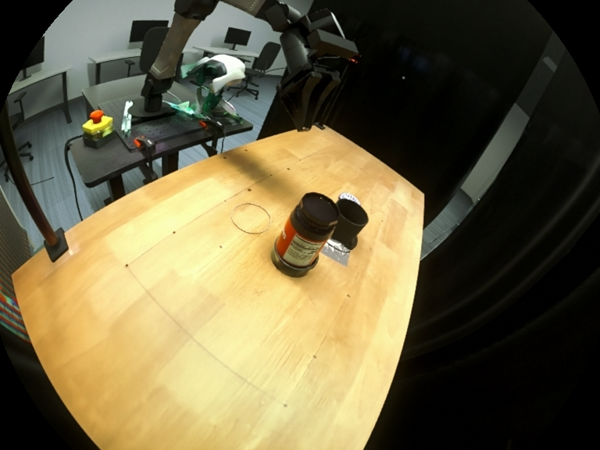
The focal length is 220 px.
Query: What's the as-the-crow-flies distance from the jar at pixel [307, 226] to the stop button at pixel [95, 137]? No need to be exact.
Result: 60 cm
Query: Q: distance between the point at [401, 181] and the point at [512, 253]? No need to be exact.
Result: 55 cm
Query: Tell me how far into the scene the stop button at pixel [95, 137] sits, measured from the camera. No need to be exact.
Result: 37 cm
